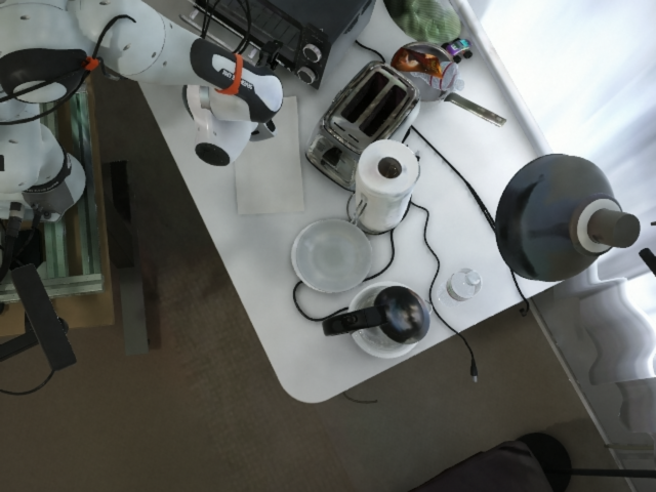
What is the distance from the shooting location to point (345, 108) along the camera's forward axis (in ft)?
5.302

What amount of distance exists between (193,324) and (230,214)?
0.771 metres

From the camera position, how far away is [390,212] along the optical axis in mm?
1575

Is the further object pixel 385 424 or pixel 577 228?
pixel 385 424

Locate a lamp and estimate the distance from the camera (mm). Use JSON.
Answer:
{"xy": [545, 224], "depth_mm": 1119}

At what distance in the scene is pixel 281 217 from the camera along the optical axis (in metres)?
1.714

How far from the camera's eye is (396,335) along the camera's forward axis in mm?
1472

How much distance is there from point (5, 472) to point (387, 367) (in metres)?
1.286

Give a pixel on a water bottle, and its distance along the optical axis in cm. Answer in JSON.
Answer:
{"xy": [458, 294], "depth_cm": 156.1}

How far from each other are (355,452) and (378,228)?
0.934 meters

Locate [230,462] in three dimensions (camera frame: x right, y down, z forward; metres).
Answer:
(-0.298, 0.659, 2.287)

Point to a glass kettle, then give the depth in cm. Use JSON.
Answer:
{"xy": [375, 325], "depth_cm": 146.3}

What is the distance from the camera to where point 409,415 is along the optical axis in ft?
7.784

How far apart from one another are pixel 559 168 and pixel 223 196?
32.39 inches

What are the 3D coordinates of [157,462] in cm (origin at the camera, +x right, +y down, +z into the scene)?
(-51.4, 65.3, 226.7)

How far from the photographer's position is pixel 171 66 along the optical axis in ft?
3.752

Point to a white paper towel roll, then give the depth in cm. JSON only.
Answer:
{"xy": [393, 195], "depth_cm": 145.8}

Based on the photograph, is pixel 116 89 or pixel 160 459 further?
pixel 116 89

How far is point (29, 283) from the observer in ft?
3.804

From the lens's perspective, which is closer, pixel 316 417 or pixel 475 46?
pixel 475 46

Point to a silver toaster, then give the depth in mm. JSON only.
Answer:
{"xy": [363, 117], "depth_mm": 1599}

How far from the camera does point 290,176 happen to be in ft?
5.701
